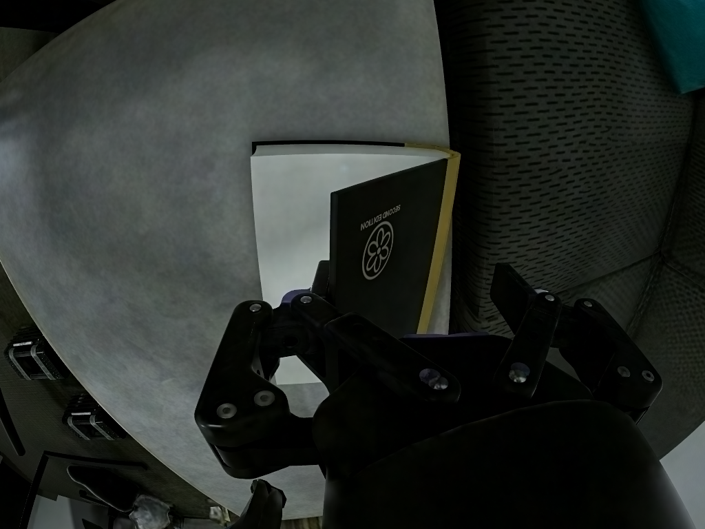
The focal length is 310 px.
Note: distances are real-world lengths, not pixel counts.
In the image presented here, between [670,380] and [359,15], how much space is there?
987 millimetres

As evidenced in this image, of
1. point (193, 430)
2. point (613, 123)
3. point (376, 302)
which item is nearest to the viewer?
point (376, 302)

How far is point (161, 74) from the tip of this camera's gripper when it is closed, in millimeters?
244

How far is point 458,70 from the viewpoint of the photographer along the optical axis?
0.314 meters

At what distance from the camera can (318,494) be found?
0.600 meters

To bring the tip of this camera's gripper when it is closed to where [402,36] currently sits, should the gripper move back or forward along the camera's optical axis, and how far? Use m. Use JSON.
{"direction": "forward", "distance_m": 0.037}

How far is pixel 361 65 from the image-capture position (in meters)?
0.216

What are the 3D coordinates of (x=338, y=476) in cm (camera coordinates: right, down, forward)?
(-0.3, 4.2, 5.2)

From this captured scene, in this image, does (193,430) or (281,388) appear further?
(193,430)

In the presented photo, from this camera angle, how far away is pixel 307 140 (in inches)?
9.37

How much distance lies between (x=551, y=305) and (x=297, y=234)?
0.179 m

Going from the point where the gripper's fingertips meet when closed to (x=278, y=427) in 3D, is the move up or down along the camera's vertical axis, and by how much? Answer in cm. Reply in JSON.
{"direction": "down", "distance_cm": 3.9}

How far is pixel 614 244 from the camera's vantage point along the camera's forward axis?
1.461ft

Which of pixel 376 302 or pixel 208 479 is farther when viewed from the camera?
pixel 208 479

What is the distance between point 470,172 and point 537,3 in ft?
0.765

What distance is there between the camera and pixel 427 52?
216 mm

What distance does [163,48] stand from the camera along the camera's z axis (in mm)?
177

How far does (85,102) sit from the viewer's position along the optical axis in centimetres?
17.9

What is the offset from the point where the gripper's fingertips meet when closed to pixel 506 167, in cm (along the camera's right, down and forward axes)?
(14.9, -11.6, 15.8)

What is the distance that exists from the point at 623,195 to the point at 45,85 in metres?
0.763

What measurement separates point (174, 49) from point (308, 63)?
0.112m

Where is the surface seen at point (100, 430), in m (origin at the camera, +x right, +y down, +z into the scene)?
(-0.962, 0.633, 0.804)

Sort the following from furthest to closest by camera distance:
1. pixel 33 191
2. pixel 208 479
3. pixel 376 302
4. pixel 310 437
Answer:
pixel 208 479
pixel 33 191
pixel 376 302
pixel 310 437

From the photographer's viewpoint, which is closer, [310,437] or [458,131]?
[310,437]

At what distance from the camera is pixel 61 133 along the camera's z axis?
0.603 ft

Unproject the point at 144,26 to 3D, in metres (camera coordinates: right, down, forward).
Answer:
(-0.169, -0.194, 0.163)

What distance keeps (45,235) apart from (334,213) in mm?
348
